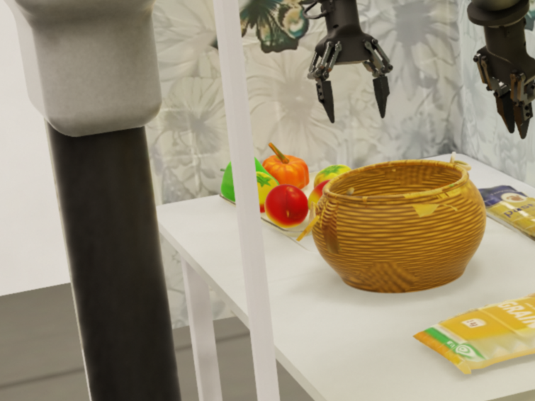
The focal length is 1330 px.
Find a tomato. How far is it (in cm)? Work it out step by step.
Position in the image: (293, 212)
Opposite edges: (267, 193), (305, 218)
Size in the image = √((305 - 267)² + (218 - 193)²) = 45 px
Physical size ≈ 7.1 cm
Distance = focal length × physical size / size in the image = 1330 × 7.1 / 45 = 209.8 cm
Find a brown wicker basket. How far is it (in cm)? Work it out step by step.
Position in the image: (412, 239)
Opposite edges: (314, 239), (486, 214)
Size in the image = √((486 - 314)² + (239 - 214)²) = 174 px
Physical size ≈ 23.8 cm
Distance = focal length × physical size / size in the image = 1330 × 23.8 / 174 = 181.9 cm
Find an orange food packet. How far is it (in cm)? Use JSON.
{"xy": [469, 329], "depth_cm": 160.3}
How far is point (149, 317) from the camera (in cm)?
186.8
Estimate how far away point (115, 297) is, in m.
1.838
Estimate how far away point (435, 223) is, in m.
1.765
